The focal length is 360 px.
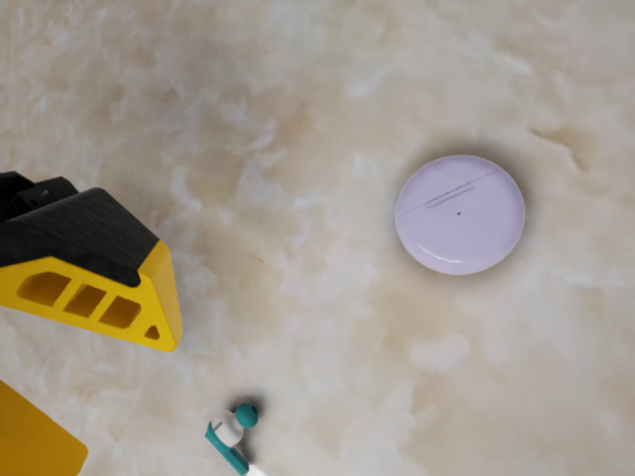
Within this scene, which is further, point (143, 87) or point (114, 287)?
point (143, 87)

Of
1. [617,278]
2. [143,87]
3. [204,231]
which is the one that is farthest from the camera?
[143,87]

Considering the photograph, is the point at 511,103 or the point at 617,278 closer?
the point at 617,278

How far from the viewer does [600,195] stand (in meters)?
0.147

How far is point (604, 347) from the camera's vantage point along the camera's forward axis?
0.140 metres

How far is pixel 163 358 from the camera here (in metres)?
0.208

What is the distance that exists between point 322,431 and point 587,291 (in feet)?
0.431

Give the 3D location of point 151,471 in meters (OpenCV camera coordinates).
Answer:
(-0.093, 0.131, 0.201)

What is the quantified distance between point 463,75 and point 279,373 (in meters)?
0.173

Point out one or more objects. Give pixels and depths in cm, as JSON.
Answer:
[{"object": "purple charging case", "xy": [487, 206], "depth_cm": 14.0}]

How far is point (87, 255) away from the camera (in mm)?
105

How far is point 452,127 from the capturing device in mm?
171

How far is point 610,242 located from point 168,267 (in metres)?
0.177

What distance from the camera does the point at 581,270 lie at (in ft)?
0.479

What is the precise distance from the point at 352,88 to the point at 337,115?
16mm

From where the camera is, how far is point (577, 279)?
14.6 centimetres

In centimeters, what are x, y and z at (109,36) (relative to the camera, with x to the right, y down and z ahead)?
(-15.2, -14.7, 26.1)

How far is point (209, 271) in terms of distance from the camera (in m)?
0.206
